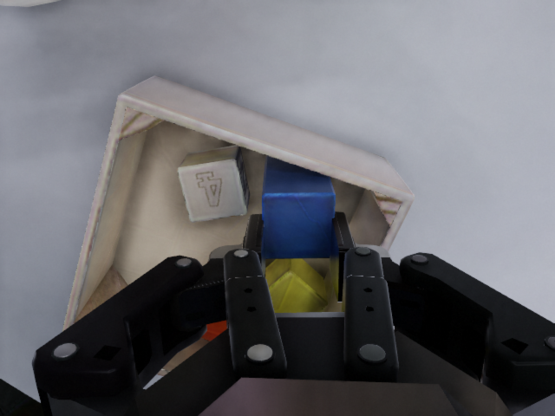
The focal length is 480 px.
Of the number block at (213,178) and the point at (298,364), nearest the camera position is the point at (298,364).
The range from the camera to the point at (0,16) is 23.9 centimeters.
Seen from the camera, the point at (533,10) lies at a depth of 23.8 centimeters.
